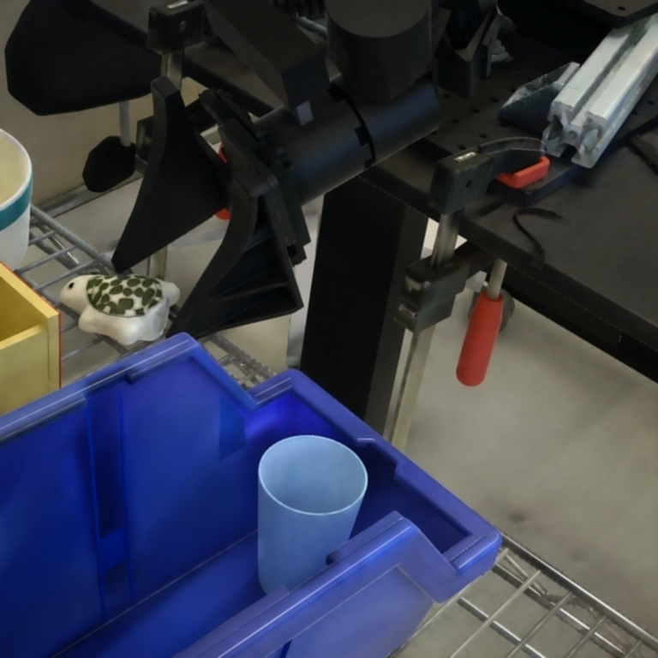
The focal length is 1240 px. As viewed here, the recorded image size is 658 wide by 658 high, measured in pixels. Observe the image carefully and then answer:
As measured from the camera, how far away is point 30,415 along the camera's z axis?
47.8 cm

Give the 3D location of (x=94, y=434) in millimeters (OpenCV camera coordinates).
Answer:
(-96, 43, 508)

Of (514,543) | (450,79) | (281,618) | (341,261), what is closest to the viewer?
(281,618)

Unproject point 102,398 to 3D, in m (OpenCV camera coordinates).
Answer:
(-0.092, 0.028, 0.502)

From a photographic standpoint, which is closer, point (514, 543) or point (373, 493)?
point (373, 493)

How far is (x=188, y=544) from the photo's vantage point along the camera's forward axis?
1.933ft

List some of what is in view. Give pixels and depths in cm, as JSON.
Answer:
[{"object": "white spotted turtle toy", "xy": [140, 299], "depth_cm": 72.0}]

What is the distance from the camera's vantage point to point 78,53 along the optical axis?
1389 millimetres

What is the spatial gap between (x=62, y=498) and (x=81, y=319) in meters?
0.217

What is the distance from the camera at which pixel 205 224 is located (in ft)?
6.135

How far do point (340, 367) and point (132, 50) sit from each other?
51.5cm

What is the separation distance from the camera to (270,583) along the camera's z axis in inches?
22.87

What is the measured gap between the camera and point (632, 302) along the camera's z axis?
0.757 m

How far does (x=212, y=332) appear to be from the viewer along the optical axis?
2.363ft

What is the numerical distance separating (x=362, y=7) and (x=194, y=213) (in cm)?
18.2

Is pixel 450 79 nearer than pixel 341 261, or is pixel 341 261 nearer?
pixel 450 79

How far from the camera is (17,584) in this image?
1.694 feet

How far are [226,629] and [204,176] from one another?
1.304 ft
